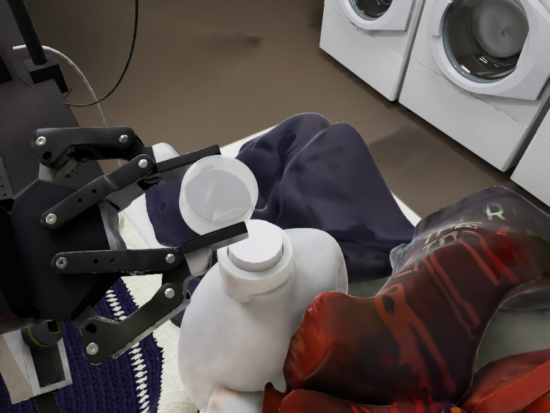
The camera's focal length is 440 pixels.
(1) closest to cam between point column 547, row 8 and point column 55, row 84?
[a] point column 547, row 8 [b] point column 55, row 84
Solution: [b] point column 55, row 84
(2) How far is point column 266, row 262 from where the picture was taken?
[a] 0.184 m [b] 0.319 m [c] 0.554 m [d] 0.106 m
Solution: [b] 0.319 m
(3) What's the distance from my viewpoint to point column 95, row 196?
[a] 0.245 m [b] 0.370 m
Solution: [a] 0.245 m
(4) Say the depth of point column 389, row 234.
[a] 0.594 m [b] 1.301 m
Solution: [a] 0.594 m
(5) Which is nearest the camera out of point column 85, row 160 and point column 132, row 305?
[a] point column 85, row 160 [b] point column 132, row 305
Solution: [a] point column 85, row 160
(6) need distance point column 266, row 262 to point column 389, row 234
[a] 0.180 m [b] 0.318 m
Solution: [b] 0.318 m
(7) Next, the distance between point column 95, row 196 and point column 85, row 160.
[a] 0.093 m [b] 0.022 m [c] 0.191 m [d] 0.045 m
Solution: [d] 0.045 m
(8) Please give distance of point column 132, row 305 from point column 547, row 8.
[a] 3.599 m [b] 1.771 m
Solution: [b] 1.771 m
